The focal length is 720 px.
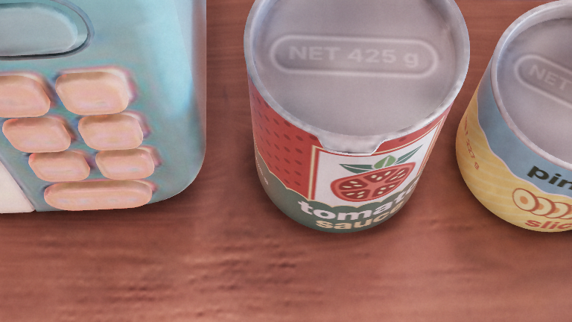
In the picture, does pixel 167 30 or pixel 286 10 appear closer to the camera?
pixel 167 30

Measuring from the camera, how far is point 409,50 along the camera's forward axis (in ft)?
0.708

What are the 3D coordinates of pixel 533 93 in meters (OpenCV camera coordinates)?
(0.082, -0.022, 0.239)

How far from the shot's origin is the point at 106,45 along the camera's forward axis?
173 millimetres

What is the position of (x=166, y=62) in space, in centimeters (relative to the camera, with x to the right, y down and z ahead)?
(-3.1, -2.5, 18.4)

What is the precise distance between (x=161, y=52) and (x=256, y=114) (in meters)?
0.051

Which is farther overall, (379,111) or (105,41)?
(379,111)

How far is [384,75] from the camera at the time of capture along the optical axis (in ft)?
0.696

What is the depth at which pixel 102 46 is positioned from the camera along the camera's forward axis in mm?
174

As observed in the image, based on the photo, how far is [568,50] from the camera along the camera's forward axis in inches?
9.67

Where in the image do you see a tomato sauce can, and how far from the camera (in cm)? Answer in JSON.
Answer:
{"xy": [311, 62], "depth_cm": 21.4}

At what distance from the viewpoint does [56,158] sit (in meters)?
0.223

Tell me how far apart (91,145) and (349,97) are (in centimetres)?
7.8

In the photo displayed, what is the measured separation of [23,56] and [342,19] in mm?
95

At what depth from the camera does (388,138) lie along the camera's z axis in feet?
0.643

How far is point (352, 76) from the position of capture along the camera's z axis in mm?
212

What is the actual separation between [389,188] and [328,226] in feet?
0.119

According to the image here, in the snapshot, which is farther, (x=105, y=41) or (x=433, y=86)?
(x=433, y=86)
